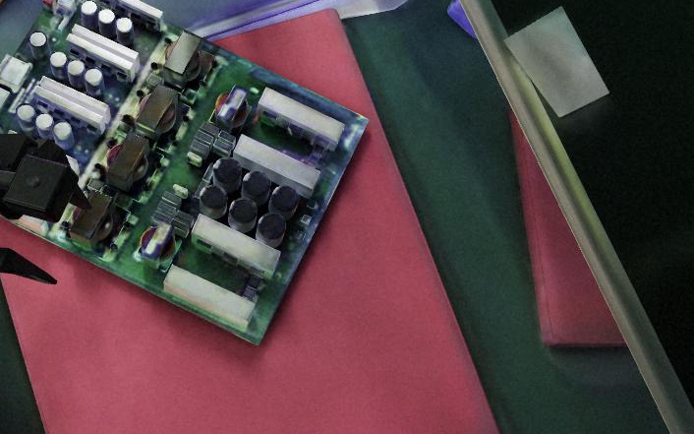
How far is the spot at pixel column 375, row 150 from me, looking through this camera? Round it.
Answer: It's about 1.18 metres away.
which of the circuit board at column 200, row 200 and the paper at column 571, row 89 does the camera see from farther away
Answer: The circuit board.
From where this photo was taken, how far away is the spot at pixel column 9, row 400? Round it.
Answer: It's about 1.08 metres away.
